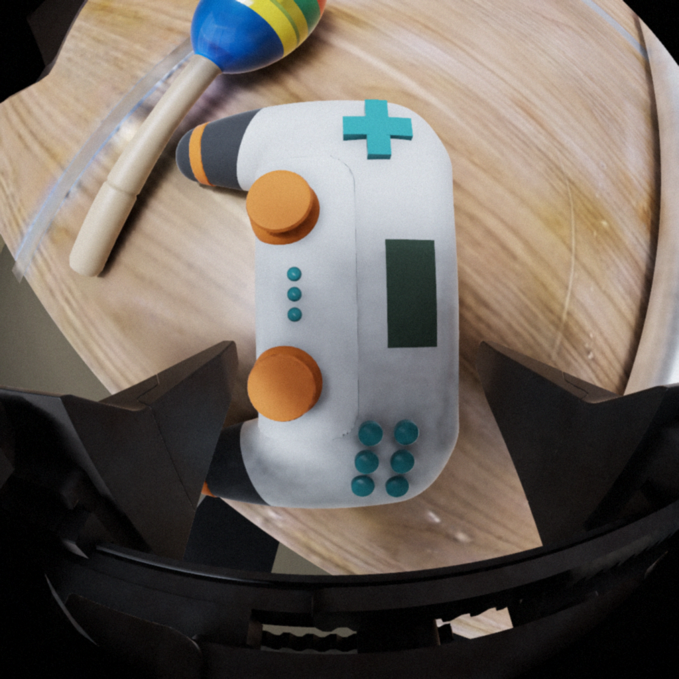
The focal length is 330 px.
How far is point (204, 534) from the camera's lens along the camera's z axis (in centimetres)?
37.4

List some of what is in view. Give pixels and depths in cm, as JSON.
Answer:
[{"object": "colourful maraca", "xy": [265, 36], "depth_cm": 9.7}]

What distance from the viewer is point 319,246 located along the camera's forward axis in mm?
88

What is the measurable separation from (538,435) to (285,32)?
0.581ft

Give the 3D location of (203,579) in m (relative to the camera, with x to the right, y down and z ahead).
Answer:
(-0.021, 0.037, 0.040)

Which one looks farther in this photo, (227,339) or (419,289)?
(227,339)

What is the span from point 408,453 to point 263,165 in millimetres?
94

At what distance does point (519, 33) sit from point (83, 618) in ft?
0.914

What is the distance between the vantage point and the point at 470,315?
5.44 inches

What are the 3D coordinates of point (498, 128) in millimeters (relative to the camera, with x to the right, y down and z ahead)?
(81, -107, 133)

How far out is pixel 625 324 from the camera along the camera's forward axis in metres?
0.138

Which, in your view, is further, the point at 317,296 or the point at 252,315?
the point at 252,315

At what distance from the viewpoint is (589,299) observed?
0.451 ft

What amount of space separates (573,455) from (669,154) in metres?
0.213

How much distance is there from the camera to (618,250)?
0.136 m

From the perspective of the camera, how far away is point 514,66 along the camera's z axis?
13.0 centimetres

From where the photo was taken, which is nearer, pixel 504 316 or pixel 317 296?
pixel 317 296

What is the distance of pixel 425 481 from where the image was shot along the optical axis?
0.306ft
